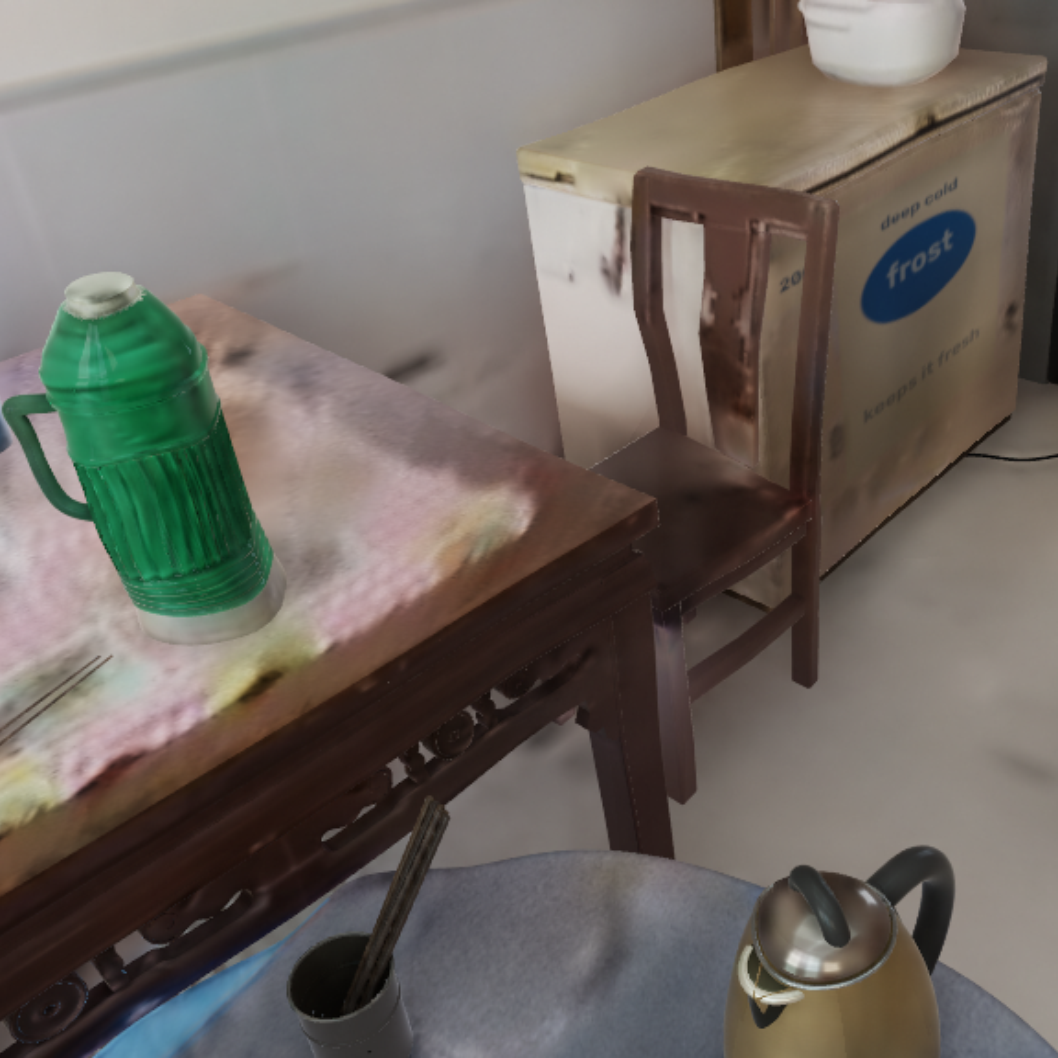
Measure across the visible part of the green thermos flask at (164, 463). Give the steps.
Actual size ≈ 16.1 cm
Endpoints: (63, 514), (228, 431)
Size in the image = √((228 - 63)² + (514 - 431)²) = 185 px
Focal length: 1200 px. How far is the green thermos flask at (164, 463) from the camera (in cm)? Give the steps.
Distance from the camera = focal length × actual size / size in the image = 1200 × 16.1 / 185 = 104.4 cm
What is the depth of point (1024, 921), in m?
1.773
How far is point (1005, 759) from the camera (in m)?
2.055
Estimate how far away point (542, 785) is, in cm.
207.2
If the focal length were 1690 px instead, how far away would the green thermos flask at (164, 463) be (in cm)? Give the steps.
Distance from the camera = focal length × actual size / size in the image = 1690 × 16.1 / 185 = 147.1 cm
